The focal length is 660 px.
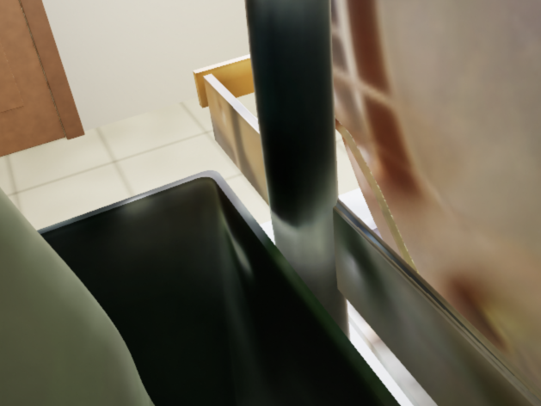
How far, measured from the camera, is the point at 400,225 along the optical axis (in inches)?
7.39

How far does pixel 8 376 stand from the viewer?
0.073m

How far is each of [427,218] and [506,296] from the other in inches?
1.15

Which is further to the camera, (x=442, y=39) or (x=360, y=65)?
(x=360, y=65)

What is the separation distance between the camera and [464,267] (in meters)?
0.175

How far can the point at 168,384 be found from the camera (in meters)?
0.161

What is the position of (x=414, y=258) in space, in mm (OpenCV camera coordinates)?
(41, 16, 186)

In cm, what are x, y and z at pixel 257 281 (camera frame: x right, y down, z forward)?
(-0.2, 1.5, 12.3)

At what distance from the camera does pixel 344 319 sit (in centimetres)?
14.0

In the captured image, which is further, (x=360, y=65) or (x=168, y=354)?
(x=360, y=65)

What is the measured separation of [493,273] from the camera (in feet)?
0.551

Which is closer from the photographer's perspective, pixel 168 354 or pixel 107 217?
pixel 107 217

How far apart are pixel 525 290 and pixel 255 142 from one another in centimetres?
7.5

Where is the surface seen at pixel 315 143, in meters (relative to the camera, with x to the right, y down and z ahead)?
(0.007, -0.010, 0.111)

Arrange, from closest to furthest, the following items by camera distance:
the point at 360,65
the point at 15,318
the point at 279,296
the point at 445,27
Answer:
the point at 15,318 → the point at 279,296 → the point at 445,27 → the point at 360,65

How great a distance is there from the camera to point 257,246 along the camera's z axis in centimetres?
11.8

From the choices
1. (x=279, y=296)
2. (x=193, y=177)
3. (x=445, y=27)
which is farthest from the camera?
(x=445, y=27)

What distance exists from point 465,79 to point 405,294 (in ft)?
0.251

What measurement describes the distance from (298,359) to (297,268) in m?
0.021

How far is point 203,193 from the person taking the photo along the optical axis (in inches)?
5.45

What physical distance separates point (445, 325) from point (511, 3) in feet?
0.277

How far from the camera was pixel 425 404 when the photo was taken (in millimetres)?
155

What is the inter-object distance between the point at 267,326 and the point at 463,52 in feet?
0.275
